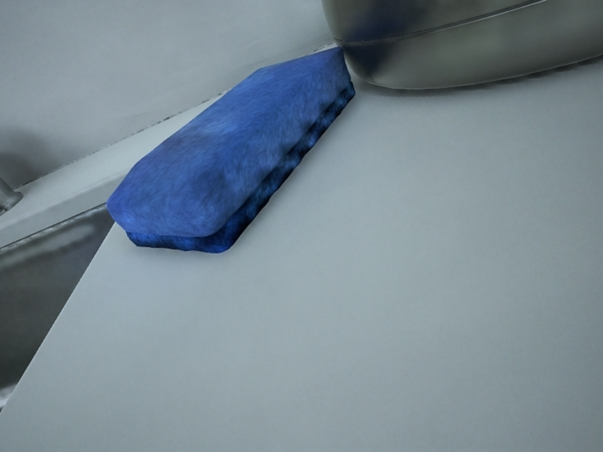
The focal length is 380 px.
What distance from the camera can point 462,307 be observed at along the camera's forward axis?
66 millimetres

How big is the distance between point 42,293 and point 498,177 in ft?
1.00

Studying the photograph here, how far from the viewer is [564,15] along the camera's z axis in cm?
10.3

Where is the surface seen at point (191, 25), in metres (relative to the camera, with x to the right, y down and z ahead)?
(-0.080, -0.144, 0.269)

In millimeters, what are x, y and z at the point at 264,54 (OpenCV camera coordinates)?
(-29, -129, 284)

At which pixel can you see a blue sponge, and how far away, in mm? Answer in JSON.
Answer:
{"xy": [290, 103], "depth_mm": 132}

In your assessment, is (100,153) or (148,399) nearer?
(148,399)

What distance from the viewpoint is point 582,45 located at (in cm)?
10.8

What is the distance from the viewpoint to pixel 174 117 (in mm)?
297

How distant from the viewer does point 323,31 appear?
280mm

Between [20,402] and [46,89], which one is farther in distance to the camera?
[46,89]

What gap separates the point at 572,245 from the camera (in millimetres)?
68

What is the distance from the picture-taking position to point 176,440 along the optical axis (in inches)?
2.58

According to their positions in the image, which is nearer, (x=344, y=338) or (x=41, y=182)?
(x=344, y=338)

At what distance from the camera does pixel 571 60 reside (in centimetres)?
11.3

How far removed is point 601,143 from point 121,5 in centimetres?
29.0

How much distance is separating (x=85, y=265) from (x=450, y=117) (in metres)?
0.25

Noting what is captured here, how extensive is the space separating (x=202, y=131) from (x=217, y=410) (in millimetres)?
98
